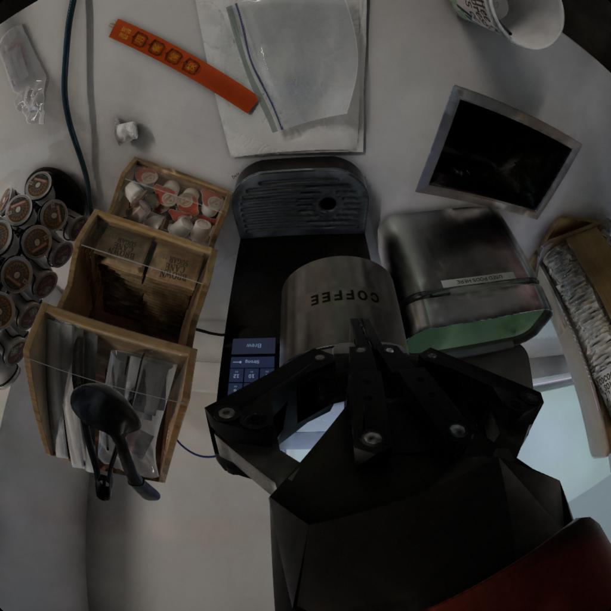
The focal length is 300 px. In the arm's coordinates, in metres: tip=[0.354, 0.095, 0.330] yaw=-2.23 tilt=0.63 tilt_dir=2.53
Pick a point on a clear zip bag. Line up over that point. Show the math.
Clear zip bag: at (281, 41)
Going straight down, the gripper lands at: (324, 130)
Offset right in the picture ≈ -0.053 m
Offset up in the picture ≈ 0.122 m
Picture right, in the arm's axes = (cos(yaw), sin(yaw)) = (cos(-2.23), sin(-2.23)) = (-0.612, -0.790)
Picture up, in the arm's axes = (-sin(yaw), cos(yaw)) = (0.790, -0.612)
Move = offset right * picture right + offset up * picture up = -0.053 * (-0.612, -0.790) + 0.122 * (0.790, -0.612) = (0.129, -0.033) m
Target = tip + move = (0.354, 0.095) + (0.129, -0.033) = (0.483, 0.062) m
Length of the move = sqrt(0.129^2 + (-0.033)^2) = 0.133 m
Lined up to begin with (within 0.02 m)? 0.133 >= 0.02, so no
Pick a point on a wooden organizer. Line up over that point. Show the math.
Wooden organizer: at (155, 363)
Going straight down, the gripper lands at: (324, 130)
Offset right in the picture ≈ -0.170 m
Offset up in the picture ≈ -0.089 m
Picture right, in the arm's axes = (cos(yaw), sin(yaw)) = (cos(-2.23), sin(-2.23)) = (-0.612, -0.790)
Picture up, in the arm's axes = (-sin(yaw), cos(yaw)) = (0.790, -0.612)
Move = offset right * picture right + offset up * picture up = -0.170 * (-0.612, -0.790) + (-0.089) * (0.790, -0.612) = (0.034, 0.189) m
Target = tip + move = (0.354, 0.095) + (0.034, 0.189) = (0.388, 0.284) m
Length of the move = sqrt(0.034^2 + 0.189^2) = 0.192 m
Lined up to begin with (within 0.02 m)? 0.192 >= 0.02, so no
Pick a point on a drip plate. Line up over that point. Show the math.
Drip plate: at (330, 190)
Going straight down, the gripper lands at: (324, 130)
Offset right in the picture ≈ 0.010 m
Offset up in the picture ≈ -0.077 m
Picture right, in the arm's axes = (cos(yaw), sin(yaw)) = (cos(-2.23), sin(-2.23)) = (-0.612, -0.790)
Picture up, in the arm's axes = (-sin(yaw), cos(yaw)) = (0.790, -0.612)
Move = offset right * picture right + offset up * picture up = 0.010 * (-0.612, -0.790) + (-0.077) * (0.790, -0.612) = (-0.067, 0.039) m
Target = tip + move = (0.354, 0.095) + (-0.067, 0.039) = (0.287, 0.134) m
Length of the move = sqrt((-0.067)^2 + 0.039^2) = 0.078 m
Lined up to begin with (within 0.02 m)? 0.078 >= 0.02, so no
